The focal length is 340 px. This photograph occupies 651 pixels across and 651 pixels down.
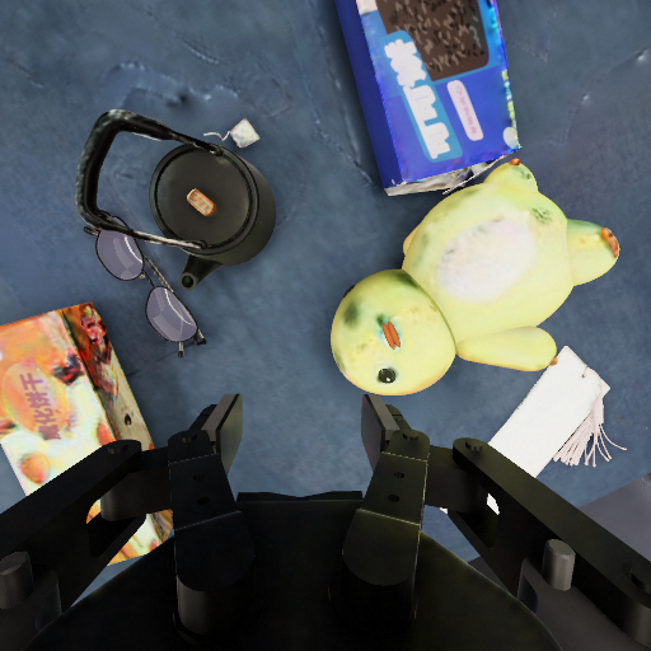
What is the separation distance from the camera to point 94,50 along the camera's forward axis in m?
0.278

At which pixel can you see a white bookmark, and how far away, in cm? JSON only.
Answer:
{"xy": [535, 432], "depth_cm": 35.8}

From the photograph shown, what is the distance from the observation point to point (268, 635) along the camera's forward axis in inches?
2.04

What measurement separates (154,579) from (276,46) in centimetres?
35.8

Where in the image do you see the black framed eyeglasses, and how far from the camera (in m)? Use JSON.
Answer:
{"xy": [164, 303], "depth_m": 0.295}

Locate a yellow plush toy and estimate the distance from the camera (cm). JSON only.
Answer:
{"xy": [393, 346], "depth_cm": 23.1}

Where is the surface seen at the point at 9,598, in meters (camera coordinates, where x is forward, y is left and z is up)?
(0.061, 0.056, -0.049)

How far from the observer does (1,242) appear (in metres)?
0.298

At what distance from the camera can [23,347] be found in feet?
0.869

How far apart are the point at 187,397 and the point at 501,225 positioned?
30.3cm

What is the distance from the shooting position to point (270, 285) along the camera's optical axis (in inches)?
12.52

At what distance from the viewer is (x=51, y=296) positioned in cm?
30.8

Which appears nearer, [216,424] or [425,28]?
[216,424]

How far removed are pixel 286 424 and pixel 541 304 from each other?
0.243m

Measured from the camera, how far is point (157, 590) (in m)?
0.058

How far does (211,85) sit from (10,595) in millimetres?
339

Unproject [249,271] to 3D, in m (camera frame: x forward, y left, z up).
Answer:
(0.315, 0.070, 0.050)

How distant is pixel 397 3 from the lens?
23.7 centimetres

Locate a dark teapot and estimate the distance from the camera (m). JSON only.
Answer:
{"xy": [87, 183], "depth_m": 0.221}

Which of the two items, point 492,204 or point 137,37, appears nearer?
point 492,204

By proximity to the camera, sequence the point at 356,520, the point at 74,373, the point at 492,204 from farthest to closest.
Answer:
the point at 74,373
the point at 492,204
the point at 356,520
